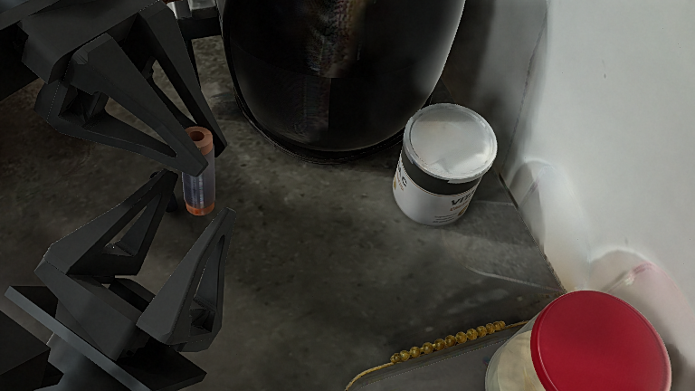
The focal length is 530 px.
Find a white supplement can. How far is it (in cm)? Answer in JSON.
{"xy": [440, 199], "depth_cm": 55.5}
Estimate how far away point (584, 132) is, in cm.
49.5
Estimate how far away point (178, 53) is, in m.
0.272
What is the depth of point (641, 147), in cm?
43.4
